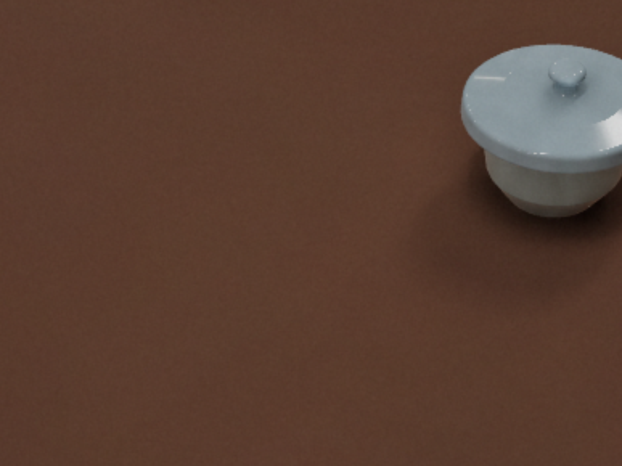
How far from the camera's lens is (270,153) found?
942 millimetres

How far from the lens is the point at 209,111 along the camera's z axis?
95.6cm

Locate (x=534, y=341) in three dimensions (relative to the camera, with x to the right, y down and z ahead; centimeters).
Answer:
(5.5, 2.7, 88.5)

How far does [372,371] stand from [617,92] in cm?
10.3

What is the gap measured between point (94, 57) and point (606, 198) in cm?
14.5

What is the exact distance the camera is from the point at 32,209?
0.918 metres

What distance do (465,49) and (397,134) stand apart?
46mm

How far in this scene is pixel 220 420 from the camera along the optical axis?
85.6cm

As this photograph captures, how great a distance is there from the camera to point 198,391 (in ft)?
2.835

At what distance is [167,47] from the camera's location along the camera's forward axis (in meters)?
0.979

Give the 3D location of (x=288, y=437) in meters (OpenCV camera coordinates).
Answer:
(-0.005, 0.048, 0.852)

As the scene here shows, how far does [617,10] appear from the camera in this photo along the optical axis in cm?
100.5

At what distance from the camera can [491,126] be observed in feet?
2.971

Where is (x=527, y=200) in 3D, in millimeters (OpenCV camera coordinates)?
(55, -8, 916)

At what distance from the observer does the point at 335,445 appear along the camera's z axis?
0.851 metres
